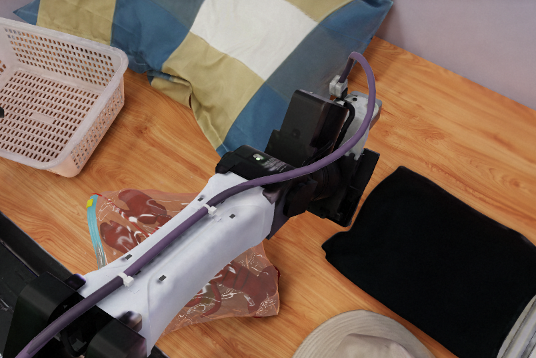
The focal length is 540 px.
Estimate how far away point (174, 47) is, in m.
0.948
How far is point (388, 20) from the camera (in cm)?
101.2
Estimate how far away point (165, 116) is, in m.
1.017
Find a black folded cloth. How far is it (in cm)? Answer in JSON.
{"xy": [427, 261], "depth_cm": 82.3}
